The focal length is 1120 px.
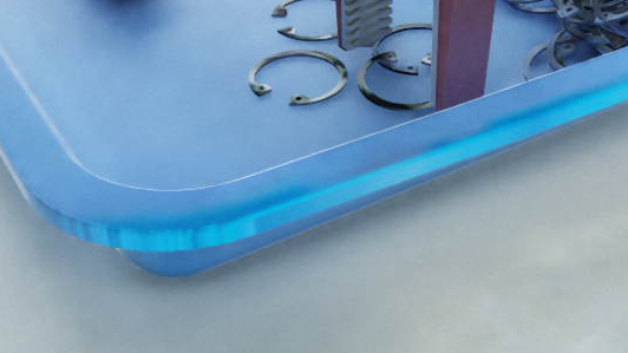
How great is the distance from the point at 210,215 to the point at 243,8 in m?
0.170

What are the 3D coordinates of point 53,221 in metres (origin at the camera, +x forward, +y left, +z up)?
(0.298, 0.069, -0.012)

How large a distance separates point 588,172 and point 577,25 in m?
0.075

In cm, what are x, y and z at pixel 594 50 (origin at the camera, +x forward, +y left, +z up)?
(40.6, -10.2, 4.6)

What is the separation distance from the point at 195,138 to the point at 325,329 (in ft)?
0.319

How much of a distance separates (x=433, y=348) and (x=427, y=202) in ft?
0.203

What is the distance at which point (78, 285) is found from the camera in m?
0.323

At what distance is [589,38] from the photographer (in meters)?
0.395

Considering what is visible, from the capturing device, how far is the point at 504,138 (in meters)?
0.321

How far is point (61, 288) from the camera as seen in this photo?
32.2 cm

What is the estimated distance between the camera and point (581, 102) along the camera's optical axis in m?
0.329

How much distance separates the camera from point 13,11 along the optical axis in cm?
44.8

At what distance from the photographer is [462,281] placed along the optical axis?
0.317m

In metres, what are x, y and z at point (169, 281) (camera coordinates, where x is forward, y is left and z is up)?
(0.322, 0.041, -0.030)

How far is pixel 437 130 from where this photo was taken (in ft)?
1.037

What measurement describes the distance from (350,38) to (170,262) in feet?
0.392

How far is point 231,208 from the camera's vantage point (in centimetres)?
29.2
